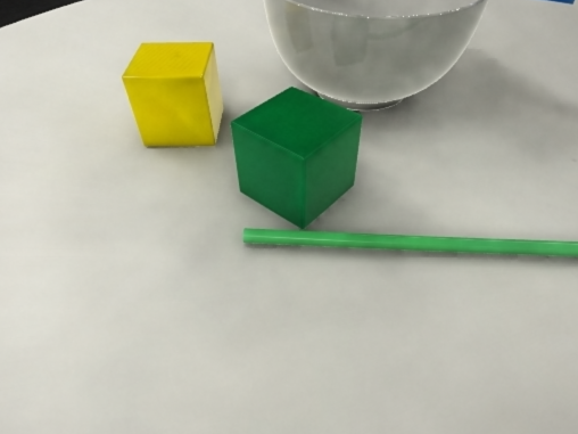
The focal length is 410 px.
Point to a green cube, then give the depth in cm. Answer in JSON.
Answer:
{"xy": [321, 145], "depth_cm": 19.9}

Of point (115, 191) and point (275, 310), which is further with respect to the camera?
point (115, 191)

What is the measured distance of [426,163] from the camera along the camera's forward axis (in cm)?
26.5

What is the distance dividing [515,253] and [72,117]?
1.013 feet

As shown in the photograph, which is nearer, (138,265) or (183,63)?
(138,265)

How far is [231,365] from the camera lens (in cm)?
17.2

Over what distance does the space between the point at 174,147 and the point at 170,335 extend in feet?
0.469

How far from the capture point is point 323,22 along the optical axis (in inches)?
9.32

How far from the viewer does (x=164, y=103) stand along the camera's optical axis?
25.9 cm

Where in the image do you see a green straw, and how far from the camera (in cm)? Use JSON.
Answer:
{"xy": [559, 245], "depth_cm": 20.5}

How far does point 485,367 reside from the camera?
0.556 ft

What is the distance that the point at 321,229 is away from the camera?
0.742 feet

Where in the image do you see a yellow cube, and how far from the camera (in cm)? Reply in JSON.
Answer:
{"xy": [191, 101], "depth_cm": 25.9}

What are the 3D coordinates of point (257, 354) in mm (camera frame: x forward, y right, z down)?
(175, -13, 59)

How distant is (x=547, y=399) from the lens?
160 millimetres

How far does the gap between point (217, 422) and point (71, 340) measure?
0.077 meters

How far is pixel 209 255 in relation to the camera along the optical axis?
0.215m

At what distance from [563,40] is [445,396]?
388mm

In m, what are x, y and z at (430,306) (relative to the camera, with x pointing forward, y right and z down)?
(0.190, 0.066, 0.042)

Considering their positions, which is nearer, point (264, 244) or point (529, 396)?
point (529, 396)
